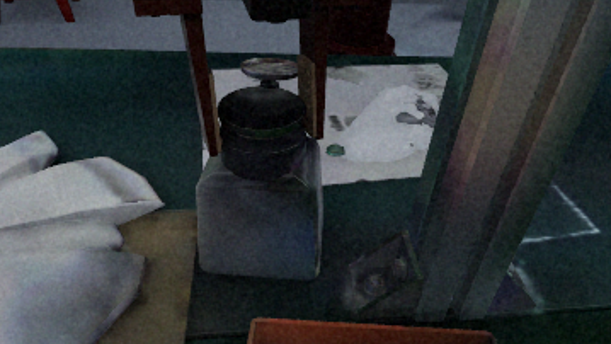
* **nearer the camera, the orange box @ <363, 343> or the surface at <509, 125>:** the surface at <509, 125>
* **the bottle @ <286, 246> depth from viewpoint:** 0.247 meters
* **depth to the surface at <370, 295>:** 0.258 meters
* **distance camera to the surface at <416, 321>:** 0.252 meters
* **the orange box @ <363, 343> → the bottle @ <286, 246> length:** 0.062 meters
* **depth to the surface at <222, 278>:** 0.268 meters
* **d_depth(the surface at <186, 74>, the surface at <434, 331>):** 0.242 meters
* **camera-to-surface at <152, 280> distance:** 0.261 meters
